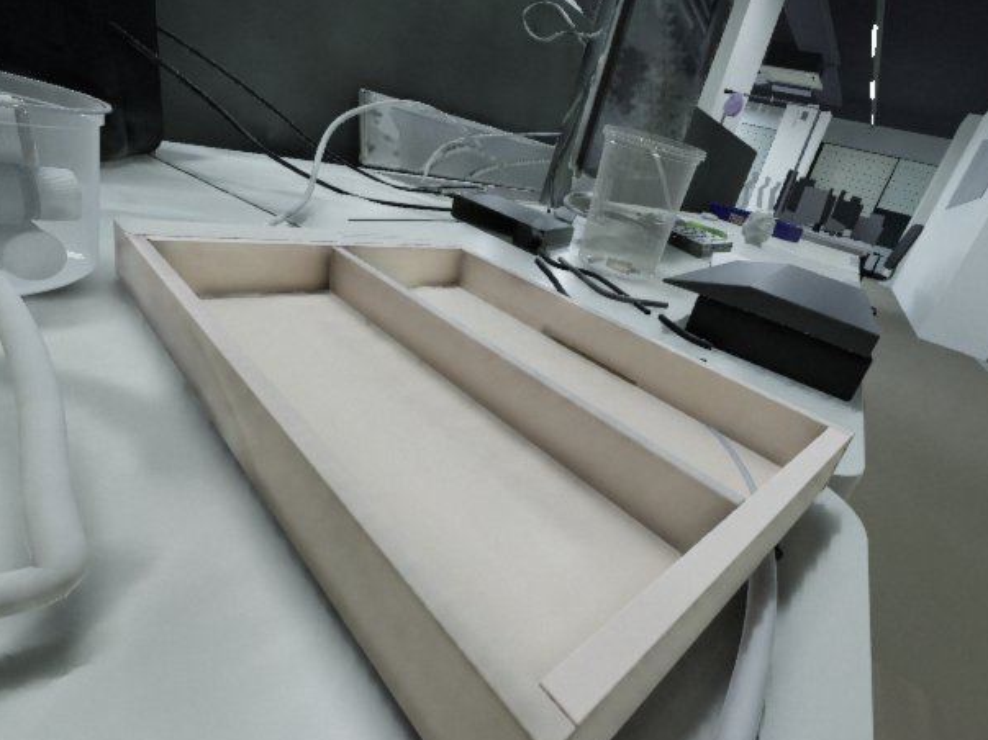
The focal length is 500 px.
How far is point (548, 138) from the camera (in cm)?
125.1
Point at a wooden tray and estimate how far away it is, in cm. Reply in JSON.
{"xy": [480, 583], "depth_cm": 12.3}
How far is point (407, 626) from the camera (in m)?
0.090
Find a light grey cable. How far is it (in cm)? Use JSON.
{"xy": [733, 726], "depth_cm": 10.4}
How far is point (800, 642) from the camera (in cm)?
14.1
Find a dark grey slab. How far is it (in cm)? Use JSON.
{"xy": [774, 297], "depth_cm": 35.0}
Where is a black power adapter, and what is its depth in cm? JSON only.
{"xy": [502, 213], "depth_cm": 55.8}
